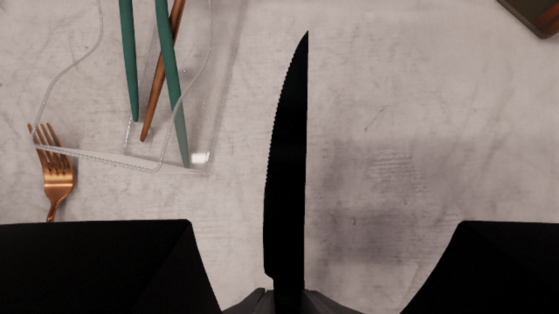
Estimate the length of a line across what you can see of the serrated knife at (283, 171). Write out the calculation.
Actual span ≈ 1.7 cm
Edge pixels: (267, 171), (305, 172)
Span in pixels = √((305 − 267)² + (172 − 171)²) = 38 px
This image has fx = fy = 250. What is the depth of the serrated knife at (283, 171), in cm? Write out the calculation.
Depth = focal length × actual span ÷ span in pixels = 250 × 1.7 ÷ 38 = 11.2 cm
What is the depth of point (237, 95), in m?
0.197
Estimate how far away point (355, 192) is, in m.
0.181
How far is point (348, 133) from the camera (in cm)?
18.5
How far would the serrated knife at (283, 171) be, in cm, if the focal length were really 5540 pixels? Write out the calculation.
Depth = focal length × actual span ÷ span in pixels = 5540 × 1.7 ÷ 38 = 247.8 cm
